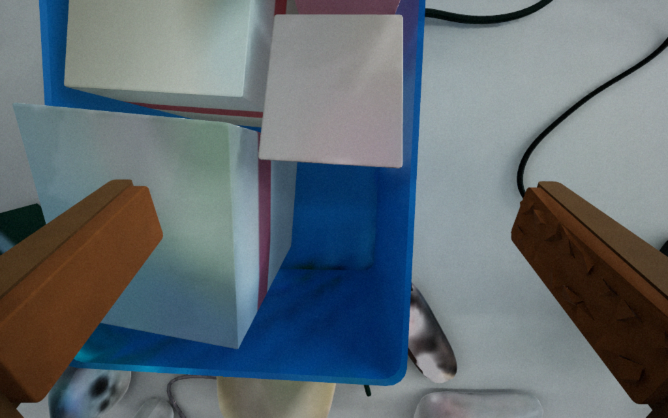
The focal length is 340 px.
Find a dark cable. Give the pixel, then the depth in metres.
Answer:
(172, 399), 0.336 metres

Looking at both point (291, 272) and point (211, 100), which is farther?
point (291, 272)

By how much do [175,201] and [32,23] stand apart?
11.84 inches

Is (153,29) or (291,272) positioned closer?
(153,29)

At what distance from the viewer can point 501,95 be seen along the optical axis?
0.289m

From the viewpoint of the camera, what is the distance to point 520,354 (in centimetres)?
32.8

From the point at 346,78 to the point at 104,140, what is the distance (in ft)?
0.282

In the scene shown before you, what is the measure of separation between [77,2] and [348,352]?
7.91 inches

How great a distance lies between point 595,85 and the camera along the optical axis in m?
0.287

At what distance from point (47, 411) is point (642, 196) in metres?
0.612

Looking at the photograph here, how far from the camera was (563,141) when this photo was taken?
295mm

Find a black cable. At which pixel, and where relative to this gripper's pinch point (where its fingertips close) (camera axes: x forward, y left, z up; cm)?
(652, 55), offset (21.1, -26.4, 12.8)

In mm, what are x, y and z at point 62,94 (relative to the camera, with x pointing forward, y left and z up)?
(155, 125, 53)

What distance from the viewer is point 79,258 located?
4.7 cm

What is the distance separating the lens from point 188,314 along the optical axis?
0.140m

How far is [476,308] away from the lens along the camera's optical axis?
320 millimetres

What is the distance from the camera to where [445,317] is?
0.322 m

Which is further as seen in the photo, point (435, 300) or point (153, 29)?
point (435, 300)

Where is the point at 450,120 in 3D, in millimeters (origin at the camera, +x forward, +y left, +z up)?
(293, -102, 77)
